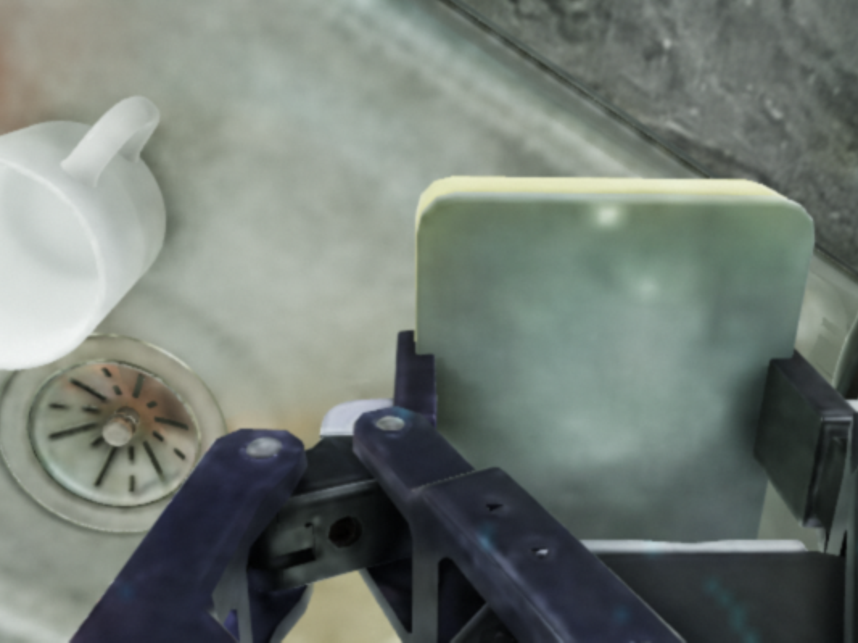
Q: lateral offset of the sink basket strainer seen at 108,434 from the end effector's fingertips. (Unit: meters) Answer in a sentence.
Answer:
In the left-right direction, the sink basket strainer seen at 108,434 is displaced from the claw by 0.20m to the left.
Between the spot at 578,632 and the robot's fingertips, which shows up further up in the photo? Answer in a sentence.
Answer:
The robot's fingertips are further up in the photo.
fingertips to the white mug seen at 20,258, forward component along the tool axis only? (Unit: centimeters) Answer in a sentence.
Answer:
The fingertips would draw level with the white mug seen at 20,258 after a forward move of 18cm.
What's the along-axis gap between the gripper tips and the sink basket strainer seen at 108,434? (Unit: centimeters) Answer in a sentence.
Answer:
Moving straight along its axis, the tool tip reaches the level of the sink basket strainer seen at 108,434 after 21cm.
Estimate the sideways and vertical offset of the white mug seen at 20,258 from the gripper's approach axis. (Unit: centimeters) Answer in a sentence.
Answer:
The sideways and vertical offset from the gripper's axis to the white mug seen at 20,258 is 21cm to the left and 3cm down.
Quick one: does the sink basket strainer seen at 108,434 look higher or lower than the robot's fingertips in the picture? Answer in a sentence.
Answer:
In the picture, the sink basket strainer seen at 108,434 appears lower than the robot's fingertips.
